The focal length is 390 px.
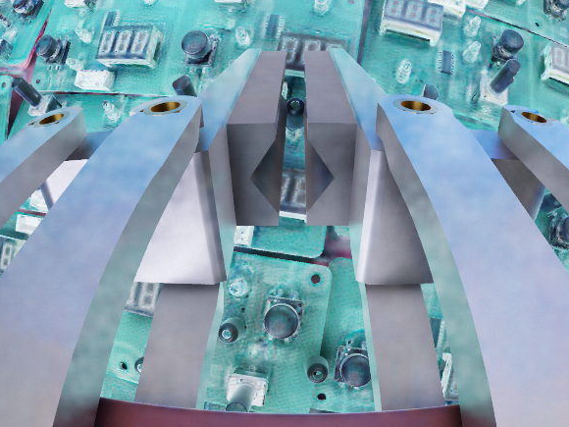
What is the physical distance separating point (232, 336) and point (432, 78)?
0.113 m

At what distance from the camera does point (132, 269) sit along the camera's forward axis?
0.089ft

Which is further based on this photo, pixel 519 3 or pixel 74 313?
pixel 519 3

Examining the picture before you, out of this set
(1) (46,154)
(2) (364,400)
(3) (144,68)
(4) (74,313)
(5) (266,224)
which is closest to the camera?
(4) (74,313)

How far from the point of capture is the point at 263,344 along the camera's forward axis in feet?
0.382

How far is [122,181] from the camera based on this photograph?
0.103 ft

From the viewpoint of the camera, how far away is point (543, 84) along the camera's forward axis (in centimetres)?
12.7

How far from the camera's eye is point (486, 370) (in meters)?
0.016

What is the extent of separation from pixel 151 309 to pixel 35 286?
0.096 m

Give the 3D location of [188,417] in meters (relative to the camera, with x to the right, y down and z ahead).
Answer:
(-0.005, 0.011, 0.019)

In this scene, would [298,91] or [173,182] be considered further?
[298,91]

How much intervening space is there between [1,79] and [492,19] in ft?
0.714

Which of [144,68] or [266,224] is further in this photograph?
[144,68]

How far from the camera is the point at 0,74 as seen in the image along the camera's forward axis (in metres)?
0.145

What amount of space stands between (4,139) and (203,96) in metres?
0.128

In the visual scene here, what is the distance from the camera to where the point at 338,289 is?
121 mm

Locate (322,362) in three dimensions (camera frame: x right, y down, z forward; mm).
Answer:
(11, 44, 108)

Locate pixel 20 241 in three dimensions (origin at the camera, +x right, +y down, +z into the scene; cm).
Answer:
(-9.8, 1.0, 12.0)

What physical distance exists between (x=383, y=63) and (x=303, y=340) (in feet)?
0.333

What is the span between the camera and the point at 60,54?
0.137 meters

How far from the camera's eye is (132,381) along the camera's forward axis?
118mm

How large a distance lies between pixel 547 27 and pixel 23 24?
9.62 inches

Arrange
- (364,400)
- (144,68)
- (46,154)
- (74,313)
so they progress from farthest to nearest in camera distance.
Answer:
(144,68) > (364,400) > (46,154) > (74,313)
